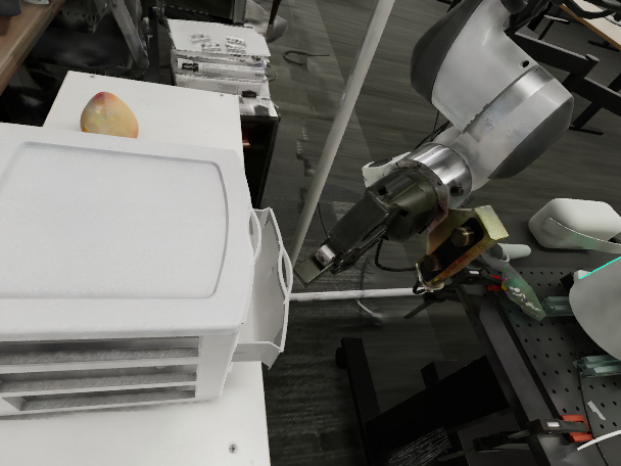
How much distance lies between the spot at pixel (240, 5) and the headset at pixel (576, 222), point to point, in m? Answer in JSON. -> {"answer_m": 1.444}
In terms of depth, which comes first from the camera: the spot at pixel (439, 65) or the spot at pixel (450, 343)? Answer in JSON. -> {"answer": "spot at pixel (439, 65)"}
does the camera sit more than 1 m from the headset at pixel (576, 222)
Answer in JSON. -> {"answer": false}
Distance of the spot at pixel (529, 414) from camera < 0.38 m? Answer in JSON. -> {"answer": false}
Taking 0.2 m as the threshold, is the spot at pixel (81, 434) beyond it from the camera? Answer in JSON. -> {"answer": true}
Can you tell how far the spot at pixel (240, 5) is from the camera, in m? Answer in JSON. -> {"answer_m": 1.456}
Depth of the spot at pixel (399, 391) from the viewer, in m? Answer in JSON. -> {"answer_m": 1.304}
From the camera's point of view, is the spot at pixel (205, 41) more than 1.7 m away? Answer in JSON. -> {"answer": false}
